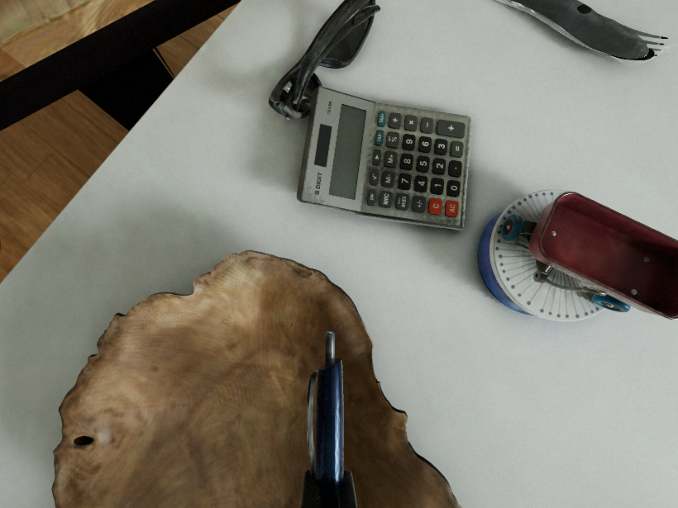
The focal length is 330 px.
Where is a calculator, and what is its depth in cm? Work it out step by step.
Pixel: (350, 172)
Endpoints: (304, 145), (467, 171)
Apparent span = √((467 - 304)² + (171 - 145)²) = 165 px
True span ≈ 14.2 cm
Distance = focal length · true span / apparent span = 330 · 14.2 / 165 = 28.4 cm
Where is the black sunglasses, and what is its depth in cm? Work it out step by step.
Pixel: (346, 47)
Endpoints: (314, 38), (348, 64)
Apparent span = √((348 - 314)² + (64 - 38)²) = 43 px
True span ≈ 3.9 cm
Distance = focal length · true span / apparent span = 330 · 3.9 / 43 = 29.9 cm
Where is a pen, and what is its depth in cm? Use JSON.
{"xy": [329, 389], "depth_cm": 13.4}
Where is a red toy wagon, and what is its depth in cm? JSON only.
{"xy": [582, 247], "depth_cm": 22.8}
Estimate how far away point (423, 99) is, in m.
0.307
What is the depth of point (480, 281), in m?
0.282
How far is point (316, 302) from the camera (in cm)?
23.7
